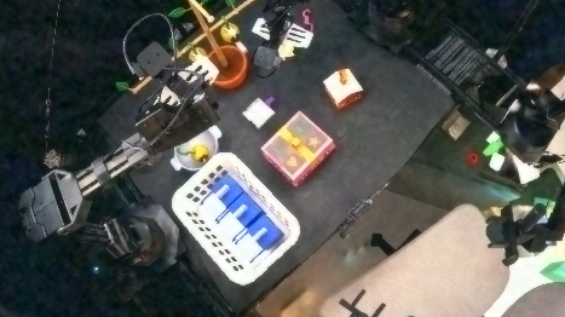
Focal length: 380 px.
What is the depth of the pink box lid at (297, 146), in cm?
93.6
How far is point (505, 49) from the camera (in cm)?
89.8
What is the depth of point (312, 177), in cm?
95.1
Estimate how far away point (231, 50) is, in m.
1.043
